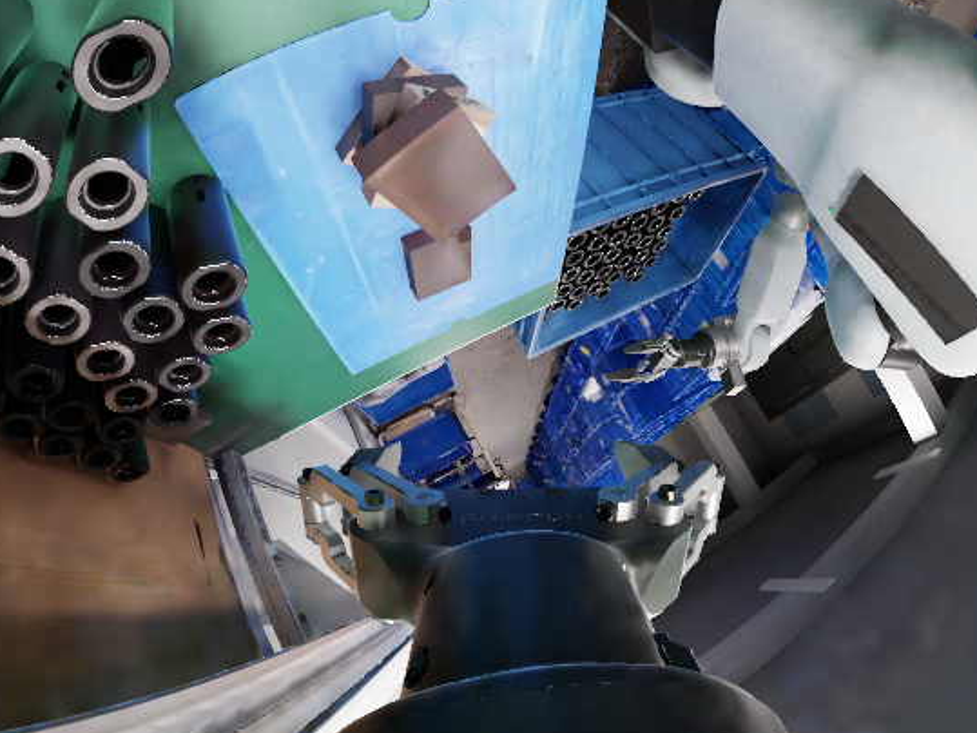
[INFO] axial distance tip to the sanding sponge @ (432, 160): 0.080 m
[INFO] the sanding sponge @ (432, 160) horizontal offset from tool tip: left by 0.046 m
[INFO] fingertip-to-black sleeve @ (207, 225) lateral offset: left by 0.196 m
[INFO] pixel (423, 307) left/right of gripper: left
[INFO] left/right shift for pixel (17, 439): left by 0.391 m
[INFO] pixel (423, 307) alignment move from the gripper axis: left by 0.095 m, up by 0.054 m
